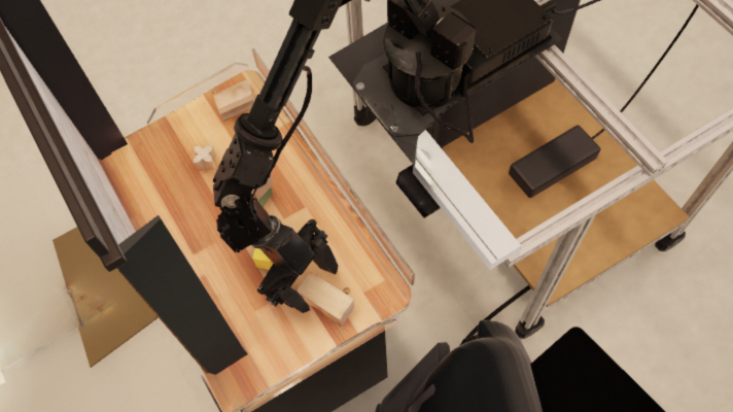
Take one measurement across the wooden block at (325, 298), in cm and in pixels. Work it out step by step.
Real size ≈ 6.5 cm
Endpoints: (302, 282), (349, 315)
Size in pixels = √((349 − 302)² + (315 − 282)²) = 57 px
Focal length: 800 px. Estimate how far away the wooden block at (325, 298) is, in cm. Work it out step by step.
Depth = focal length × real size / size in pixels = 800 × 6.5 / 57 = 91.2 cm
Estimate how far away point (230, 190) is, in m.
0.784
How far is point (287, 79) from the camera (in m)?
0.723
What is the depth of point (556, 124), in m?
1.394
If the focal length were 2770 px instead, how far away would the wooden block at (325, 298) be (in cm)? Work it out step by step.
Depth = focal length × real size / size in pixels = 2770 × 6.5 / 57 = 315.9 cm
